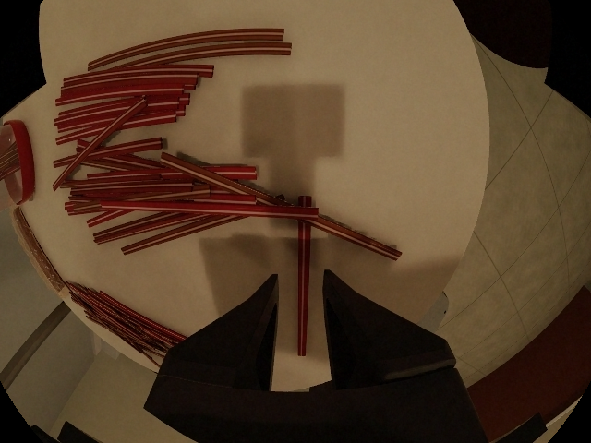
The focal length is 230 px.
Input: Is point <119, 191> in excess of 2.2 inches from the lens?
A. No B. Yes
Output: B
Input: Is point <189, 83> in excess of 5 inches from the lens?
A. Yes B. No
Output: B
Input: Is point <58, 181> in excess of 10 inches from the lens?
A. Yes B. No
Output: B
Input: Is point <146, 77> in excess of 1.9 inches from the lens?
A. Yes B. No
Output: A
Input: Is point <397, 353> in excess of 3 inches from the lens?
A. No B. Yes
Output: A
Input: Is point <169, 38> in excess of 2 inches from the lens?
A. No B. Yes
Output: B
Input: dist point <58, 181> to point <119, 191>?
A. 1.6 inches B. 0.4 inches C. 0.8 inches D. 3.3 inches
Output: D
